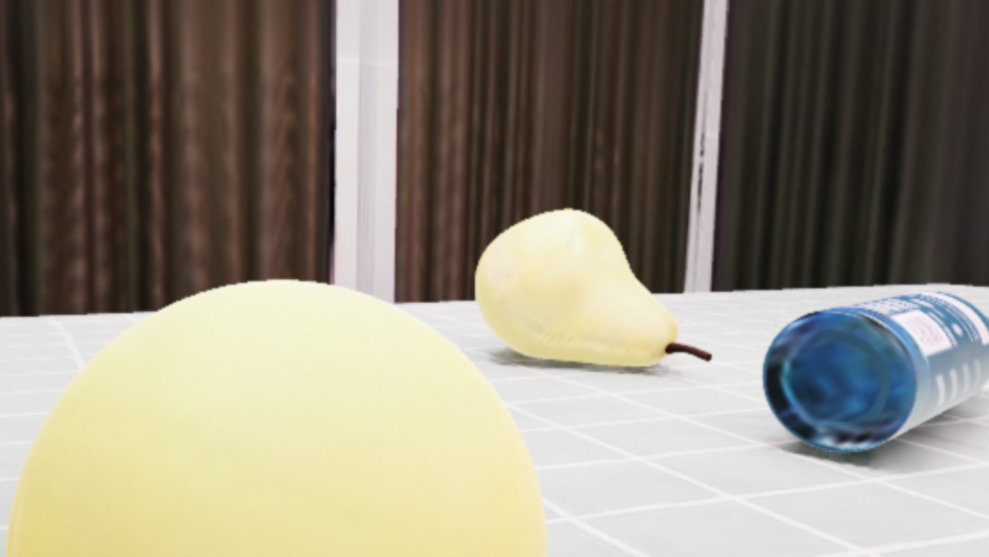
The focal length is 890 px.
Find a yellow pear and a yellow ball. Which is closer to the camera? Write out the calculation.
Yellow pear: at (575, 260), depth ≈ 39.6 cm
Yellow ball: at (207, 552), depth ≈ 7.8 cm
Depths: 7.8 < 39.6
Answer: yellow ball
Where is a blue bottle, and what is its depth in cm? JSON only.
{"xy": [888, 385], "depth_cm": 24.9}
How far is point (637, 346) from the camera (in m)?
0.388
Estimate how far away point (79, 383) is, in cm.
9.6
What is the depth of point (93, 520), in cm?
8.3
